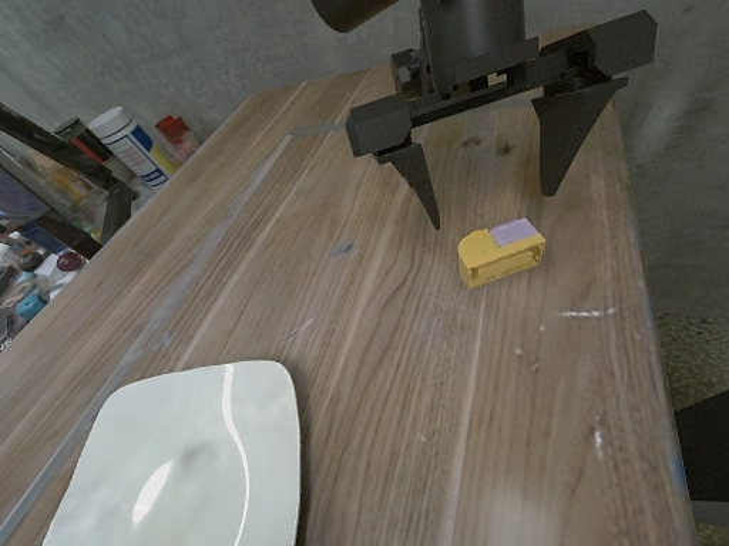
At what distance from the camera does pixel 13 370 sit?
1.281ft

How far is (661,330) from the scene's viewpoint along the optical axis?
94.7 centimetres

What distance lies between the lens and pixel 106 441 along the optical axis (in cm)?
26.2

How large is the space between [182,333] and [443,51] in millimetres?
362

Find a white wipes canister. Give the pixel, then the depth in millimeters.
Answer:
(151, 162), 841 millimeters

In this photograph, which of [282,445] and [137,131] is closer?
[282,445]

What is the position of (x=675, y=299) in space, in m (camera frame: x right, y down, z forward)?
(0.953, 0.081, 0.907)

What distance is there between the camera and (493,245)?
244mm

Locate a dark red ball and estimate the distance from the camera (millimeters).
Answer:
[73,260], 757 millimeters

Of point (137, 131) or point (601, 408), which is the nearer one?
point (601, 408)

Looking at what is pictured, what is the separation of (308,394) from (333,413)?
0.029 m

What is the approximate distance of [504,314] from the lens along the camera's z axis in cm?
24.1

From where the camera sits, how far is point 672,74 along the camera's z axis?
1.639ft

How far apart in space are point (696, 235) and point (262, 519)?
1.048 metres

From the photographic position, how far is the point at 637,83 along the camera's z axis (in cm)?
52.3

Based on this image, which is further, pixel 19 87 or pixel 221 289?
pixel 19 87

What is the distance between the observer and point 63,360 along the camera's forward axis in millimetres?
372

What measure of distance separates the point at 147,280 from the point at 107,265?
125 millimetres

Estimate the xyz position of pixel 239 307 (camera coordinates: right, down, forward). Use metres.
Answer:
(-0.141, 0.039, 0.334)
